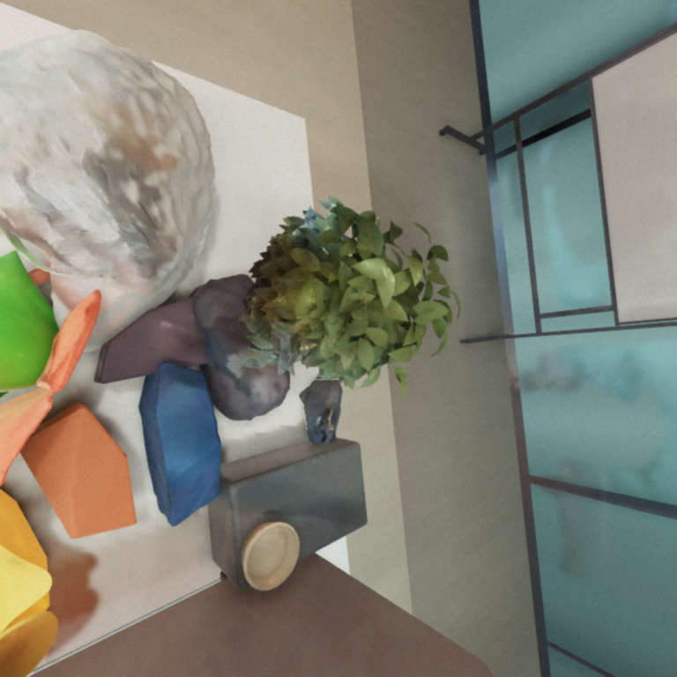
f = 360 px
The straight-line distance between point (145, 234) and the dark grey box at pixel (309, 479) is 349 millimetres.
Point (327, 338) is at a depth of 342 millimetres.
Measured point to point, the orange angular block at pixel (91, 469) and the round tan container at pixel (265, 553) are 215 millimetres apart.
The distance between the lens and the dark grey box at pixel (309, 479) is 481 millimetres.
